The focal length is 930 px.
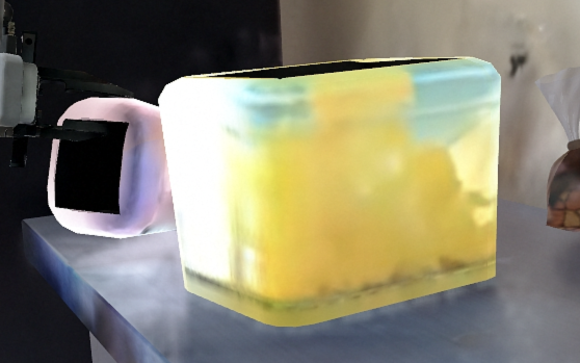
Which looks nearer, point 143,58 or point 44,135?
point 44,135

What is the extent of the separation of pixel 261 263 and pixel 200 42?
1.572 feet

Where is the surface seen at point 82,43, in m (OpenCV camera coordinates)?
(-0.205, -0.137, 0.920)

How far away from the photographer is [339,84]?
519 mm

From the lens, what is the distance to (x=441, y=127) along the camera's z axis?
1.843 ft

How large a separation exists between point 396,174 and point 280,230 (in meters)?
0.08

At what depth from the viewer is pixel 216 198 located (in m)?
0.56

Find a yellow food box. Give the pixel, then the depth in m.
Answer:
(339, 170), 0.525 m

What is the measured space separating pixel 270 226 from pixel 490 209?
0.524 ft

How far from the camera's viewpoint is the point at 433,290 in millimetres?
580

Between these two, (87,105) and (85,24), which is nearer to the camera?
(87,105)

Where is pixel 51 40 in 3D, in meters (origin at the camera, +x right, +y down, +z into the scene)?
(-0.233, -0.138, 0.908)

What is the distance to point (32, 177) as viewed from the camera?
92.0cm

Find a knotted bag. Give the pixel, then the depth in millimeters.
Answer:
(571,202), 666 millimeters

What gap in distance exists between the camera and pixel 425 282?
575 mm

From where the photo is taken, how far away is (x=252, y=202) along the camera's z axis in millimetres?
525

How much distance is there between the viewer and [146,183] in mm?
697

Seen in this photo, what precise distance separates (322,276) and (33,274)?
49.0 cm

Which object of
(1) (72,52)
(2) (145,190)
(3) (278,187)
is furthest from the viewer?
(1) (72,52)
